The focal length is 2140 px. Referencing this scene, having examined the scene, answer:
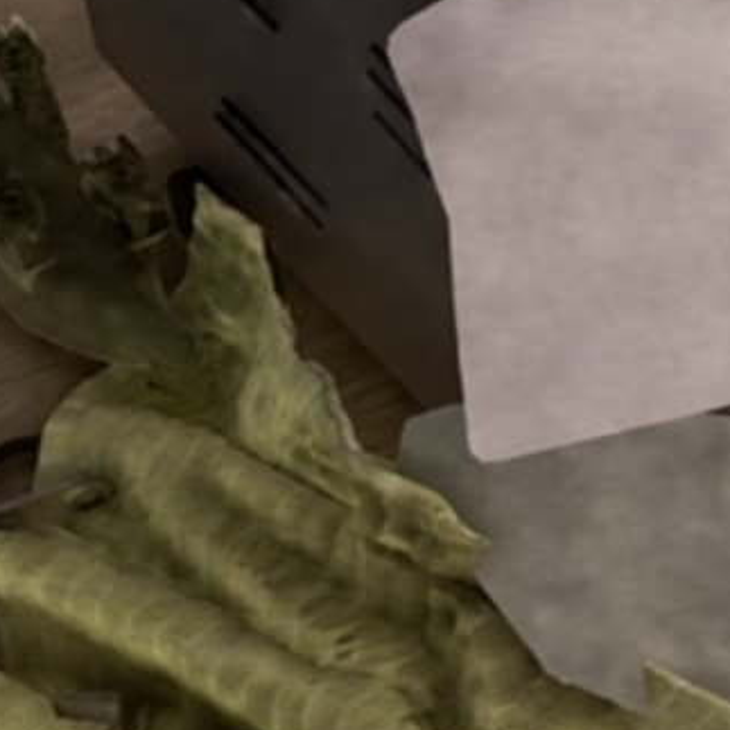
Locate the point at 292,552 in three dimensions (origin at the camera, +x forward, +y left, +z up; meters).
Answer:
(0.547, 0.019, -0.048)

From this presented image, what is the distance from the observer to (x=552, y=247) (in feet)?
1.35

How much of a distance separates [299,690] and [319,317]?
165 millimetres

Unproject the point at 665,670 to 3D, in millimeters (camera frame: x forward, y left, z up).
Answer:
(466, -66, -67)

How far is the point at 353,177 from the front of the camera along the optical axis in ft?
1.74

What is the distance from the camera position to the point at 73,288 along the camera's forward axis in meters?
0.60

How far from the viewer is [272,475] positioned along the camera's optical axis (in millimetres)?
561

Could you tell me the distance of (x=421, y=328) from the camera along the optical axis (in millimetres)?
559

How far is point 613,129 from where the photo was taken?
414 millimetres

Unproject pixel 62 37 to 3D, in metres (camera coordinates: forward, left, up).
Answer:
(0.708, 0.099, 0.107)

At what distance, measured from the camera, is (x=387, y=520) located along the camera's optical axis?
51.7cm

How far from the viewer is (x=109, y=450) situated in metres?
0.60

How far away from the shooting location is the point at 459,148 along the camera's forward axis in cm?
40.8

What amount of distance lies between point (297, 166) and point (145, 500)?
9.8 centimetres

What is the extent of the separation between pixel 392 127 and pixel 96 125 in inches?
8.72
